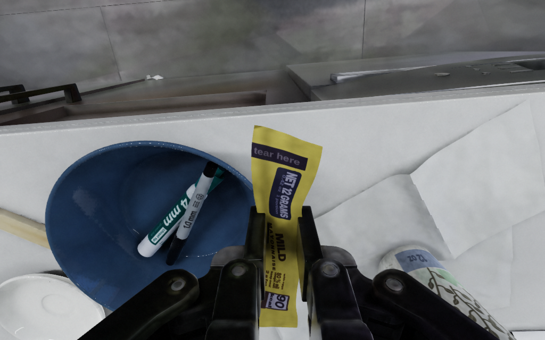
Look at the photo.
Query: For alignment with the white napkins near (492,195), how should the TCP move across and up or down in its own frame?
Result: right: 21.1 cm / down: 5.4 cm
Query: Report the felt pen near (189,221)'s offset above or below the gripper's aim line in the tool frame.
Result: down: 6.0 cm
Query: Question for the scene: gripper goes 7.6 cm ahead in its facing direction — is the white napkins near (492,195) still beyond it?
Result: yes
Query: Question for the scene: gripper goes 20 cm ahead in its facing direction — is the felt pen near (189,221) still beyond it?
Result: no
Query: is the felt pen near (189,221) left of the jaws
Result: yes
